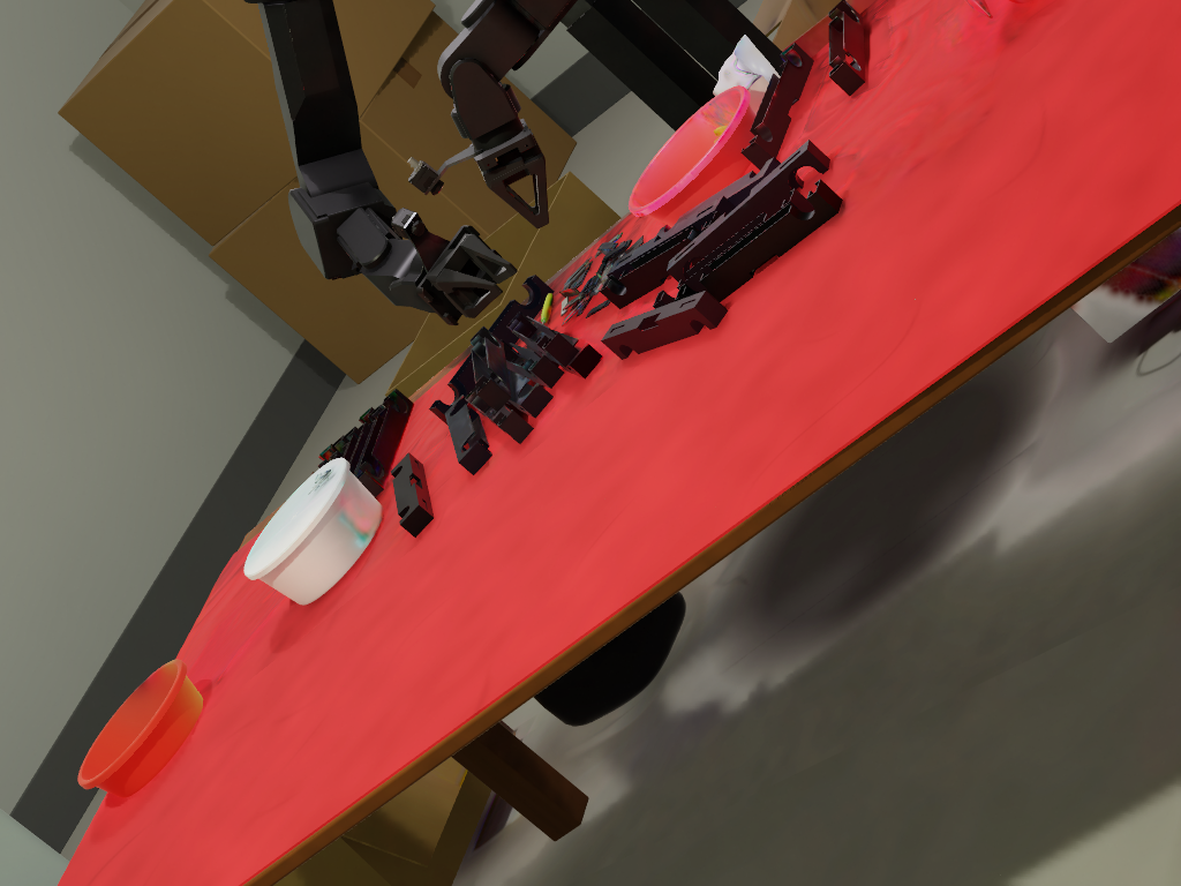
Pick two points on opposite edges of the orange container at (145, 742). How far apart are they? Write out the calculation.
Physical size: about 15.1 cm
Edges: (100, 788), (188, 678)
Size in pixels = sqrt((188 - 100)^2 + (788 - 678)^2) = 141 px
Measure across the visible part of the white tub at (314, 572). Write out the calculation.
Physical size: about 14.1 cm
Edges: (285, 595), (371, 494)
Size in pixels = sqrt((371 - 285)^2 + (595 - 494)^2) = 133 px
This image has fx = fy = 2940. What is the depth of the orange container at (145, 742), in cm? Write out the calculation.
Distance from the camera = focal length * physical size / size in pixels = 2940 * 15.1 / 141 = 314.9 cm
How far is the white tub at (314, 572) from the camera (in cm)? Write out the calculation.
Distance from the camera = focal length * physical size / size in pixels = 2940 * 14.1 / 133 = 311.7 cm
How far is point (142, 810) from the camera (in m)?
3.12
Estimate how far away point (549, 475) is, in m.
2.79
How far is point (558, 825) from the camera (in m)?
3.56
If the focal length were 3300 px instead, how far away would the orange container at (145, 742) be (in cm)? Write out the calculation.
Distance from the camera = focal length * physical size / size in pixels = 3300 * 15.1 / 141 = 353.4 cm
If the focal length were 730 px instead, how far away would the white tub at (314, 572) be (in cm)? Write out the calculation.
Distance from the camera = focal length * physical size / size in pixels = 730 * 14.1 / 133 = 77.4 cm
